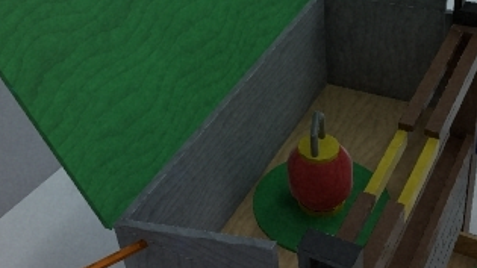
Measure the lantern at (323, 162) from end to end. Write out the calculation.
Actual size ~ 3.4 cm
Edge pixels: (289, 185), (345, 149)
Apparent size = sqrt((345 - 289)**2 + (185 - 149)**2) = 67 px
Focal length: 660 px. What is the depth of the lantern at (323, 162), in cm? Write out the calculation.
Distance = focal length * actual size / apparent size = 660 * 3.4 / 67 = 33.5 cm
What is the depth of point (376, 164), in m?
0.371
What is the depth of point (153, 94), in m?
0.301
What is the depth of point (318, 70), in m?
0.422
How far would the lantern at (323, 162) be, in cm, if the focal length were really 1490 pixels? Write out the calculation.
Distance = focal length * actual size / apparent size = 1490 * 3.4 / 67 = 75.6 cm
